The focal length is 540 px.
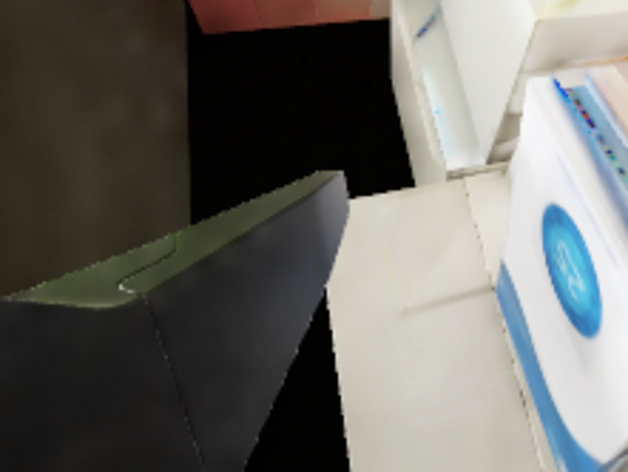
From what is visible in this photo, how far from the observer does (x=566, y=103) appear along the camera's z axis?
137mm

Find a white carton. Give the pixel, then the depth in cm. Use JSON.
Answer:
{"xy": [419, 427], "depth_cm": 24.8}

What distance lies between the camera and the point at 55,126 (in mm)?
288

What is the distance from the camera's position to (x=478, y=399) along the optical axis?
0.809 ft

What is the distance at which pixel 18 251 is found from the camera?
252mm

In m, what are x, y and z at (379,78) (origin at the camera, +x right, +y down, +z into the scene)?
(0.066, -0.146, 0.493)

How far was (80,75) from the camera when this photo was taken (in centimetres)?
31.8

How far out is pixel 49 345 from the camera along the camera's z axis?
6.3 cm

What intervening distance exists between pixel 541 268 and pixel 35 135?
0.21 meters

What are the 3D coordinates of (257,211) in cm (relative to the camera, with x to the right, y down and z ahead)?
(-0.6, -0.5, 9.4)

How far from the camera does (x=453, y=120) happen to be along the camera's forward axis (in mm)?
295

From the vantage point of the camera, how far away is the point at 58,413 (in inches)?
2.59
